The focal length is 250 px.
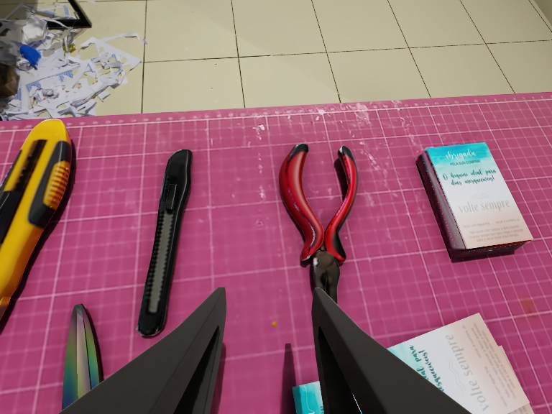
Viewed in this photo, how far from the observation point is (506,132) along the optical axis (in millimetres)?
226

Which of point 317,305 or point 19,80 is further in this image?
point 19,80

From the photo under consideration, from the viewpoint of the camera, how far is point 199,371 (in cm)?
8.5

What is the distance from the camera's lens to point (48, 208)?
16.5 centimetres

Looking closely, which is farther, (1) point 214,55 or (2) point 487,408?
(1) point 214,55

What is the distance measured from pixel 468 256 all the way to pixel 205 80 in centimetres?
131.4

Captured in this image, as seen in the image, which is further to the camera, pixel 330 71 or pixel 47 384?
pixel 330 71

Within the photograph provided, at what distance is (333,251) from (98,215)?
6.63 inches

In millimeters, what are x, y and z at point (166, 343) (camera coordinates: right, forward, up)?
(-28, 63, -34)

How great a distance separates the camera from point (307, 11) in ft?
4.689

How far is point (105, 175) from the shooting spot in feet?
0.624

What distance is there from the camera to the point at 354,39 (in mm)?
1369

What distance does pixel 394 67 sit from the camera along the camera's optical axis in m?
1.314

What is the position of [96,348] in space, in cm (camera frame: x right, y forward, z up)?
(-10.5, 14.7, -8.3)

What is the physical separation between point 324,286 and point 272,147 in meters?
0.116

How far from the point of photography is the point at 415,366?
0.149 metres

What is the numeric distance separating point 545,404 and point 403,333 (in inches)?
3.61

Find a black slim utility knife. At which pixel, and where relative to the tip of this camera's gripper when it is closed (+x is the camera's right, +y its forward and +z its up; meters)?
[177,197], offset (-0.068, 0.073, 0.046)
